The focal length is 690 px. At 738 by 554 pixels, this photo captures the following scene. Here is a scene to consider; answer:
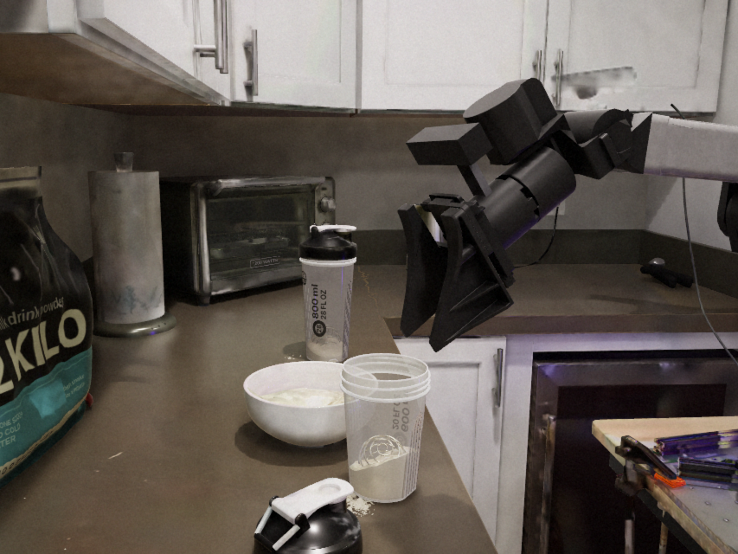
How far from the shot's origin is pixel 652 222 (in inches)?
82.28

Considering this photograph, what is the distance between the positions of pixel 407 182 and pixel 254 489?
1.438 meters

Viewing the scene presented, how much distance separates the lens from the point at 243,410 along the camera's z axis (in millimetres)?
924

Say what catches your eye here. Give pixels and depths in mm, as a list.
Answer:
- cabinet door [131,20]: 556 mm
- clear shaker bottle [318,281]: 1095 mm
- white bowl [308,429]: 765 mm
- open clear cup [390,461]: 681 mm
- white paper towel roll [126,262]: 1246 mm

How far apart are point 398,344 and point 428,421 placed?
56.2cm

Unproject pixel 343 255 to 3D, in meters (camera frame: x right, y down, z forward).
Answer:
(-0.040, -0.034, 1.088)

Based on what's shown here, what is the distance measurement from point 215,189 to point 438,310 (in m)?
0.967

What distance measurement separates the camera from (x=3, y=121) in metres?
1.060

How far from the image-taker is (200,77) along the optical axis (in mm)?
944

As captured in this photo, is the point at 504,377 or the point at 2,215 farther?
the point at 504,377

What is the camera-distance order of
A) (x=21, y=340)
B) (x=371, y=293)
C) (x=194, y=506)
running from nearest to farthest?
(x=194, y=506), (x=21, y=340), (x=371, y=293)

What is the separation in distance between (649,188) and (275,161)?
1128mm

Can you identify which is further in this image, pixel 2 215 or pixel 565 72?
pixel 565 72

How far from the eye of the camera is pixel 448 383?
4.902 feet

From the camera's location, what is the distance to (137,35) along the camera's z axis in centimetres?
57.7

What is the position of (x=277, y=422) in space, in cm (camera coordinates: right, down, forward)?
(-10.4, 16.5, 77.0)

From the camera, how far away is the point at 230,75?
4.538ft

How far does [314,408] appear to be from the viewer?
0.758m
